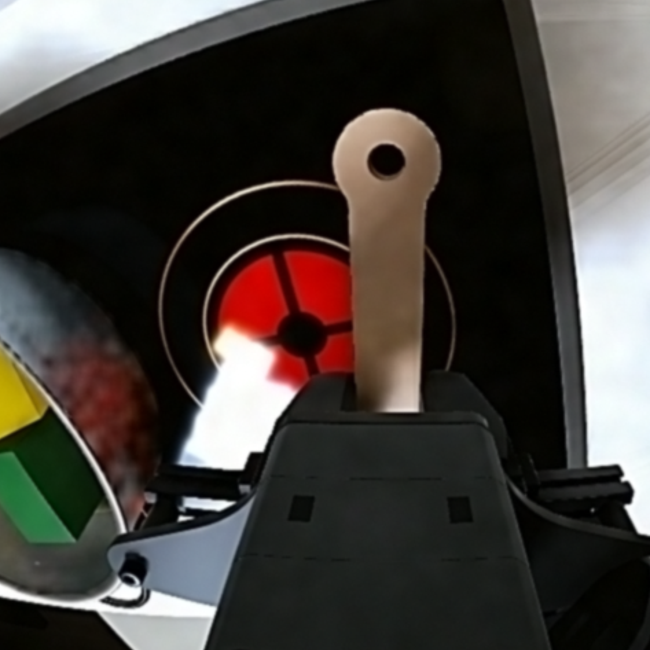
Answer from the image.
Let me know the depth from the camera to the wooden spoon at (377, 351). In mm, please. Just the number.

121

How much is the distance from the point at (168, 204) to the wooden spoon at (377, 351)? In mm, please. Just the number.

74

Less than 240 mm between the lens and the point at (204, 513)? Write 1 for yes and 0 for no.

1

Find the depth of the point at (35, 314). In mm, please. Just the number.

125

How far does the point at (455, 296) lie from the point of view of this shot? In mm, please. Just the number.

144

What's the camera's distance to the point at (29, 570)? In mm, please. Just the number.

161

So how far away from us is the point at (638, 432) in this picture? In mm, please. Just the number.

161

